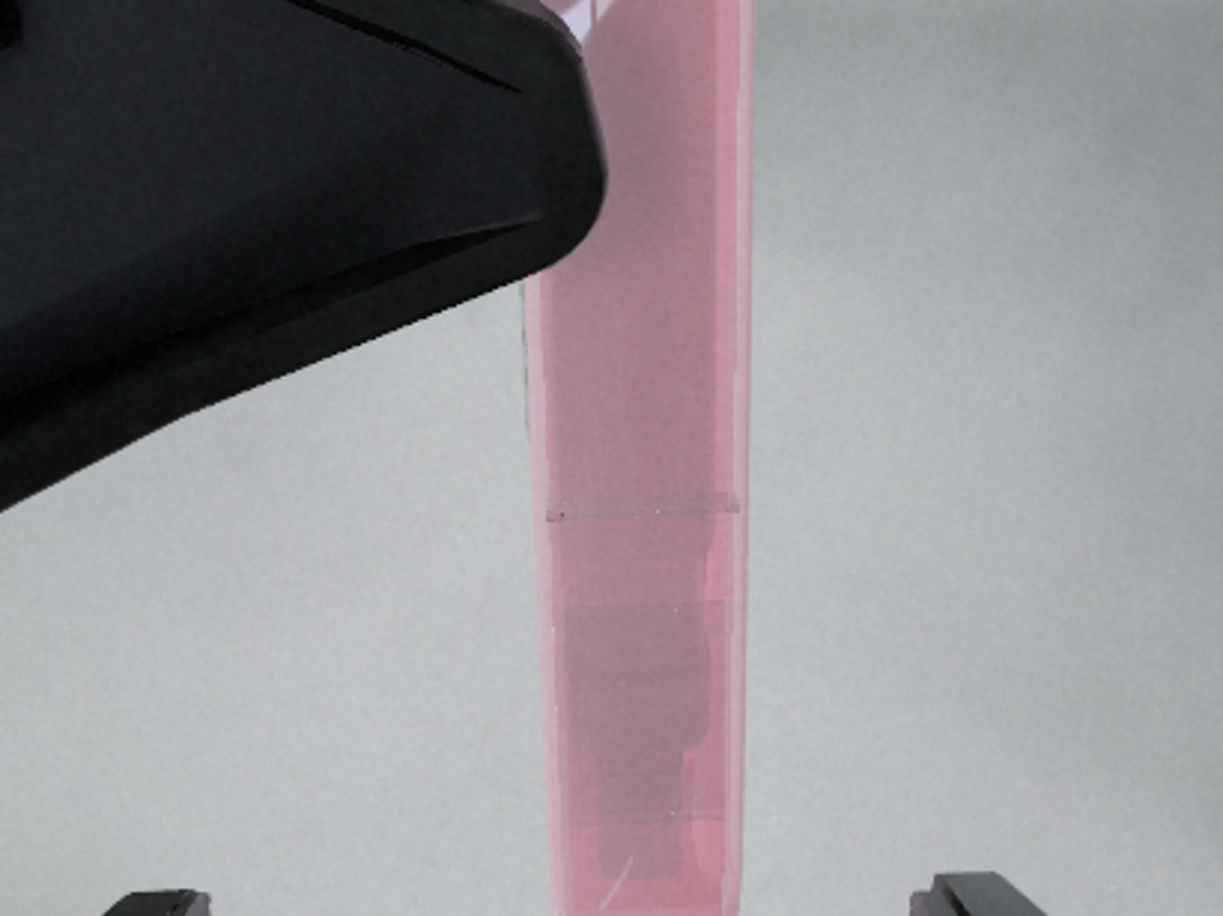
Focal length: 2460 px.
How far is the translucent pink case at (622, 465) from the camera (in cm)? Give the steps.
True size: about 1.4 cm
Edges: (531, 464), (748, 468)
Apparent size = sqrt((748 - 531)^2 + (468 - 464)^2) = 217 px
Distance from the camera = focal length * true size / apparent size = 2460 * 1.4 / 217 = 15.9 cm
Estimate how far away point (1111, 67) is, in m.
0.29
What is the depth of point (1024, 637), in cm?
31.7
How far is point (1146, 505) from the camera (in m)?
0.30
